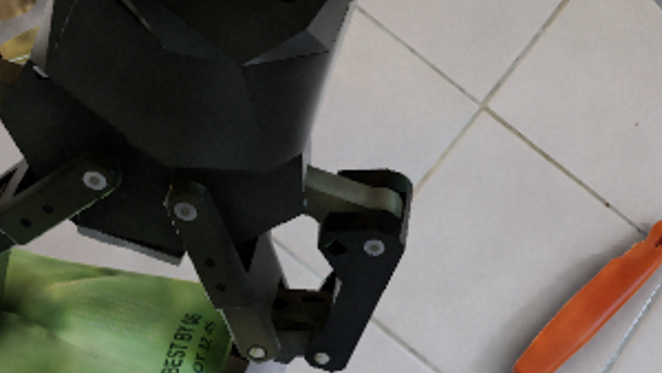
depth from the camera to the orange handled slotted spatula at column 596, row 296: 18in
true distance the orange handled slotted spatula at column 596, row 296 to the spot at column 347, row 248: 8in
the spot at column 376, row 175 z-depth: 12in
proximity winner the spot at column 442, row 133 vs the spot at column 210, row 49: The spot at column 210, row 49
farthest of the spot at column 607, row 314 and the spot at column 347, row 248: The spot at column 607, row 314
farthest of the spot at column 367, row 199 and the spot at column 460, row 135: The spot at column 460, row 135
